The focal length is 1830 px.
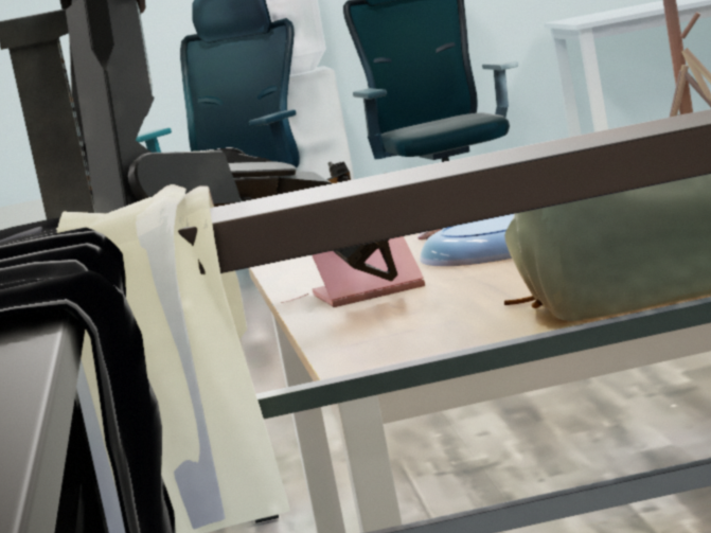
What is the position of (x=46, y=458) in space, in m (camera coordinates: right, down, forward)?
(-0.192, 0.119, 1.133)

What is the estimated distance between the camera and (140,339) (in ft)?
5.394

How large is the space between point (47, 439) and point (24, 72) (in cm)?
155.0

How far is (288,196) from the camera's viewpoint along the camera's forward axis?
2078mm

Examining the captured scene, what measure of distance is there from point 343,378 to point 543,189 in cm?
31.6

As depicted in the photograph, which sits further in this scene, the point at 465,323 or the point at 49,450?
the point at 465,323

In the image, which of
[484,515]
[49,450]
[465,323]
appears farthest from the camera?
[465,323]

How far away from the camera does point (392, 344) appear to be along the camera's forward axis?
2342 millimetres

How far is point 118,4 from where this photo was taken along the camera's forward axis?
7.981 ft

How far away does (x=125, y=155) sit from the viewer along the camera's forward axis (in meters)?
2.331

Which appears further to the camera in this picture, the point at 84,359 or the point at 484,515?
the point at 484,515

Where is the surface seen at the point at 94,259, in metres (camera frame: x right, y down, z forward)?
(-0.259, -0.007, 1.819)

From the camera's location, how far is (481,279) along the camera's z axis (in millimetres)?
2665

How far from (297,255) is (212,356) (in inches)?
5.67

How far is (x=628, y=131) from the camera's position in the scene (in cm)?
209.4

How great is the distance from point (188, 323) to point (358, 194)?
235 mm

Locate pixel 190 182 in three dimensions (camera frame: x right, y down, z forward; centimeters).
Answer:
(-21.3, -10.8, 235.9)

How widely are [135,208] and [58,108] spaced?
670mm

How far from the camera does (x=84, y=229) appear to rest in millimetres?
1984

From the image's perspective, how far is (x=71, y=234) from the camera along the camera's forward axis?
73.94 inches

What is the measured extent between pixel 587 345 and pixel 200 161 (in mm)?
590

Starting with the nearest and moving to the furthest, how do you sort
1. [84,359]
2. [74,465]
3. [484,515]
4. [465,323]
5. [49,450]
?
[49,450]
[74,465]
[84,359]
[484,515]
[465,323]

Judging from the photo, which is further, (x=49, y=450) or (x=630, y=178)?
(x=630, y=178)
